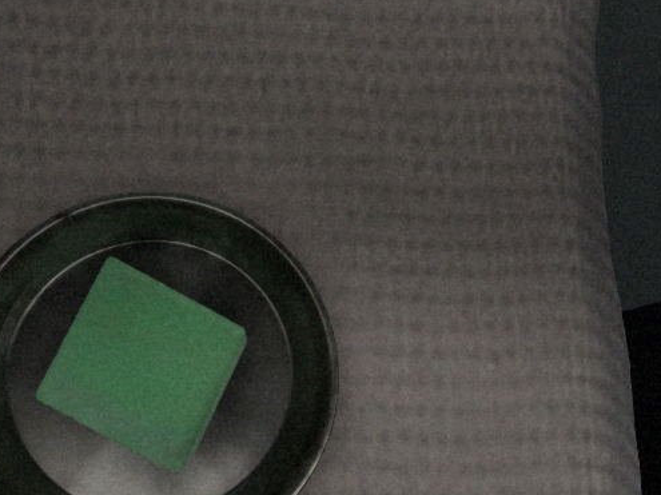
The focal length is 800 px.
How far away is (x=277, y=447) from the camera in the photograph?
12.20 inches

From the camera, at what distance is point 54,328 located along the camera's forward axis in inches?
12.10

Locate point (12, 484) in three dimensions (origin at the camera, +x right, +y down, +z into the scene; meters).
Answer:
(-0.116, 0.087, 0.286)

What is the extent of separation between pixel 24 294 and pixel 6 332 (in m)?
0.02

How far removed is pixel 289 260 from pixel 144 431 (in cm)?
9.1

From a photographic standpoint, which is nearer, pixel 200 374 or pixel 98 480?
pixel 200 374

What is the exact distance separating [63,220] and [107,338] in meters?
0.07

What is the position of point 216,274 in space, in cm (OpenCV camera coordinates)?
(-4.6, 1.1, 32.2)

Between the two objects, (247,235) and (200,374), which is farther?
(247,235)

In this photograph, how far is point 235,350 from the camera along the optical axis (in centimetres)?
26.6

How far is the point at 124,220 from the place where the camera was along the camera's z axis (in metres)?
0.31

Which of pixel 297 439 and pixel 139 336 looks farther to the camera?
pixel 297 439

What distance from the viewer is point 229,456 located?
0.31 m

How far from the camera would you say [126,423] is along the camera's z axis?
0.26 m

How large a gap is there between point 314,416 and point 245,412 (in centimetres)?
2.8

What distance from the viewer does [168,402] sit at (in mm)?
259

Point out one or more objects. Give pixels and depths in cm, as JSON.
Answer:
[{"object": "green cube", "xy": [128, 382], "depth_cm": 25.8}]

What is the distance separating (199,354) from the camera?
0.864 ft
